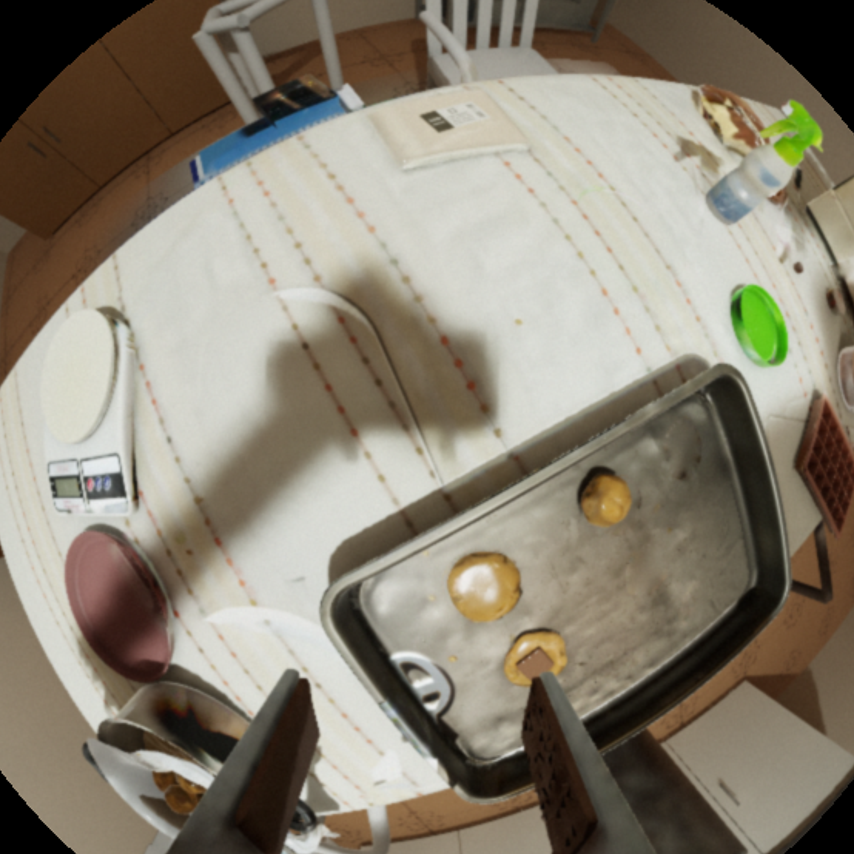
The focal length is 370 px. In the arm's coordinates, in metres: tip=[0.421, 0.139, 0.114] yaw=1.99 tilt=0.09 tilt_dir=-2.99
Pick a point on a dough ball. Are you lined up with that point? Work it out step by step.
Dough ball: pixel (595, 500)
Where the gripper would land: (420, 542)
Error right in the picture ≈ 0.137 m
Error up in the picture ≈ 0.034 m
Picture right, in the arm's axes = (cos(yaw), sin(yaw)) = (cos(1.99), sin(1.99)) = (-0.407, 0.913)
Picture up, in the arm's axes = (-sin(yaw), cos(yaw)) = (-0.913, -0.407)
Move = error right × picture right + error up × picture up = 0.137 × (-0.407, 0.913) + 0.034 × (-0.913, -0.407) = (-0.087, 0.111) m
New position = tip + move = (0.421, 0.139) + (-0.087, 0.111) = (0.334, 0.250) m
Distance to move = √((-0.087)² + 0.111²) = 0.141 m
Lined up (within 0.02 m)? 0.141 ≥ 0.02, so no
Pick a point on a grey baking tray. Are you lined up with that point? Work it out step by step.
Grey baking tray: pixel (711, 589)
Where the gripper would land: (420, 542)
Error right in the picture ≈ 0.313 m
Error up in the picture ≈ -0.077 m
Picture right, in the arm's axes = (cos(yaw), sin(yaw)) = (cos(1.99), sin(1.99)) = (-0.407, 0.913)
Picture up, in the arm's axes = (-sin(yaw), cos(yaw)) = (-0.913, -0.407)
Move = error right × picture right + error up × picture up = 0.313 × (-0.407, 0.913) + (-0.077) × (-0.913, -0.407) = (-0.057, 0.317) m
New position = tip + move = (0.421, 0.139) + (-0.057, 0.317) = (0.364, 0.456) m
Distance to move = √((-0.057)² + 0.317²) = 0.322 m
Lined up (within 0.02 m)? 0.322 ≥ 0.02, so no
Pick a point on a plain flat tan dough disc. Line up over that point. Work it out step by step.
Plain flat tan dough disc: pixel (480, 574)
Where the gripper would land: (420, 542)
Error right in the picture ≈ 0.048 m
Error up in the picture ≈ -0.026 m
Picture right, in the arm's axes = (cos(yaw), sin(yaw)) = (cos(1.99), sin(1.99)) = (-0.407, 0.913)
Picture up, in the arm's axes = (-sin(yaw), cos(yaw)) = (-0.913, -0.407)
Move = error right × picture right + error up × picture up = 0.048 × (-0.407, 0.913) + (-0.026) × (-0.913, -0.407) = (0.004, 0.054) m
New position = tip + move = (0.421, 0.139) + (0.004, 0.054) = (0.425, 0.193) m
Distance to move = √(0.004² + 0.054²) = 0.054 m
Already lined up (within 0.02 m)? 0.054 ≥ 0.02, so no
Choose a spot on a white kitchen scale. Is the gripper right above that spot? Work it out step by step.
White kitchen scale: pixel (90, 478)
Where the gripper would land: (420, 542)
Error right in the picture ≈ -0.345 m
Error up in the picture ≈ 0.048 m
Picture right, in the arm's axes = (cos(yaw), sin(yaw)) = (cos(1.99), sin(1.99)) = (-0.407, 0.913)
Picture up, in the arm's axes = (-sin(yaw), cos(yaw)) = (-0.913, -0.407)
Move = error right × picture right + error up × picture up = -0.345 × (-0.407, 0.913) + 0.048 × (-0.913, -0.407) = (0.097, -0.335) m
New position = tip + move = (0.421, 0.139) + (0.097, -0.335) = (0.518, -0.196) m
Distance to move = √(0.097² + (-0.335)²) = 0.349 m
Lined up (within 0.02 m)? 0.349 ≥ 0.02, so no
